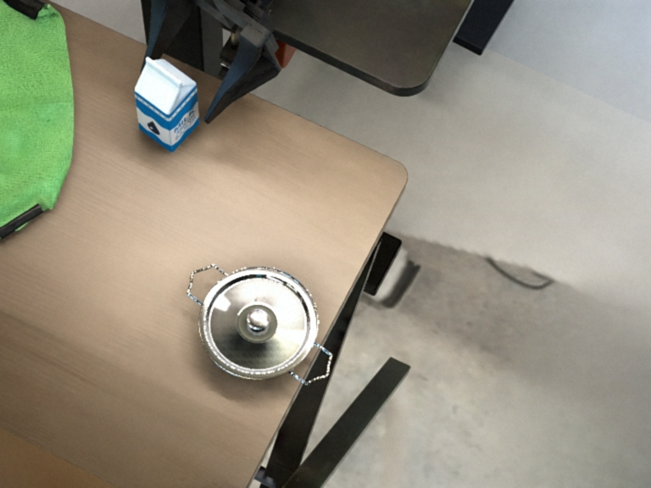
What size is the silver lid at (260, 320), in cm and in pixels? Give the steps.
Actual size: about 9.8 cm
Opposite edges: (217, 364), (298, 283)
Size in the image = sqrt((298 - 217)^2 + (364 - 283)^2) = 115 px
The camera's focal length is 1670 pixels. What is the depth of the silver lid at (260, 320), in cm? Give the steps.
Depth = focal length * actual size / size in the image = 1670 * 9.8 / 115 = 142.3 cm
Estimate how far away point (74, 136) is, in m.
1.492
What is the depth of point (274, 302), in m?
1.405
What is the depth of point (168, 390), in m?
1.405
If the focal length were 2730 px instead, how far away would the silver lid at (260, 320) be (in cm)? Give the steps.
Depth = focal length * actual size / size in the image = 2730 * 9.8 / 115 = 232.6 cm
